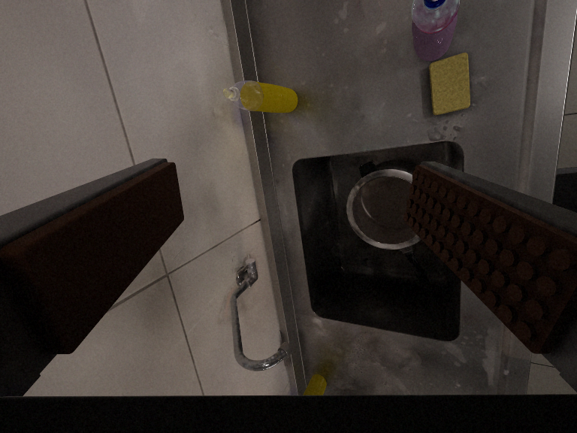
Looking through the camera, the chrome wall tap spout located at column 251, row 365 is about 41 centimetres away.
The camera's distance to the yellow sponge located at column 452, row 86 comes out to 49 centimetres.
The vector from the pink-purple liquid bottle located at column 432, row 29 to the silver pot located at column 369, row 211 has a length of 65 centimetres.
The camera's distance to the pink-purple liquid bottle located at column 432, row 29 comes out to 36 centimetres.
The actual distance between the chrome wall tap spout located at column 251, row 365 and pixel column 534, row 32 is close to 72 centimetres.
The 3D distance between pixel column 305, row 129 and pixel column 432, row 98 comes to 28 centimetres.
